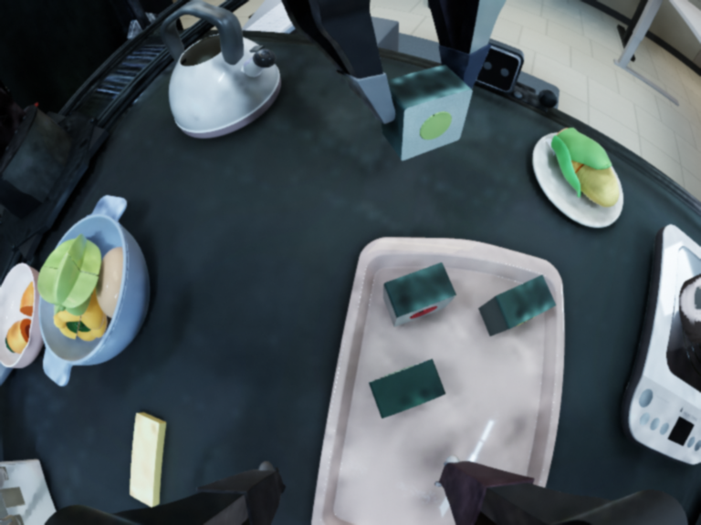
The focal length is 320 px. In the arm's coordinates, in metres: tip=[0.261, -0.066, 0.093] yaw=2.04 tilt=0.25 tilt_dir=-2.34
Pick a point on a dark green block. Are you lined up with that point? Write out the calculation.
Dark green block: pixel (419, 128)
Going straight down, the gripper lands at: (369, 432)
Error right in the picture ≈ 0.028 m
Error up in the picture ≈ 0.143 m
Picture right, in the arm's axes = (cos(yaw), sin(yaw)) = (cos(2.04), sin(2.04)) = (-0.452, 0.892)
Picture up, in the arm's axes = (-sin(yaw), cos(yaw)) = (-0.892, -0.452)
Move = error right × picture right + error up × picture up = 0.028 × (-0.452, 0.892) + 0.143 × (-0.892, -0.452) = (-0.140, -0.040) m
Goal = tip + move = (0.261, -0.066) + (-0.140, -0.040) = (0.121, -0.106) m
Distance to move = √((-0.140)² + (-0.040)²) = 0.146 m
Lined up (within 0.02 m)? 0.146 ≥ 0.02, so no
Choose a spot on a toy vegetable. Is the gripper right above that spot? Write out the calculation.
Toy vegetable: pixel (587, 155)
Going straight down, the gripper lands at: (369, 432)
Error right in the picture ≈ 0.176 m
Error up in the picture ≈ 0.184 m
Picture right, in the arm's axes = (cos(yaw), sin(yaw)) = (cos(2.04), sin(2.04)) = (-0.452, 0.892)
Picture up, in the arm's axes = (-sin(yaw), cos(yaw)) = (-0.892, -0.452)
Move = error right × picture right + error up × picture up = 0.176 × (-0.452, 0.892) + 0.184 × (-0.892, -0.452) = (-0.244, 0.074) m
Goal = tip + move = (0.261, -0.066) + (-0.244, 0.074) = (0.017, 0.008) m
Distance to move = √((-0.244)² + 0.074²) = 0.255 m
Lined up (within 0.02 m)? 0.255 ≥ 0.02, so no
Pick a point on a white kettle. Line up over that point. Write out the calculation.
White kettle: pixel (234, 80)
Going straight down, the gripper lands at: (369, 432)
Error right in the picture ≈ -0.113 m
Error up in the picture ≈ 0.275 m
Picture right, in the arm's axes = (cos(yaw), sin(yaw)) = (cos(2.04), sin(2.04)) = (-0.452, 0.892)
Picture up, in the arm's axes = (-sin(yaw), cos(yaw)) = (-0.892, -0.452)
Move = error right × picture right + error up × picture up = -0.113 × (-0.452, 0.892) + 0.275 × (-0.892, -0.452) = (-0.194, -0.225) m
Goal = tip + move = (0.261, -0.066) + (-0.194, -0.225) = (0.067, -0.291) m
Distance to move = √((-0.194)² + (-0.225)²) = 0.297 m
Lined up to begin with (within 0.02 m)? 0.297 ≥ 0.02, so no
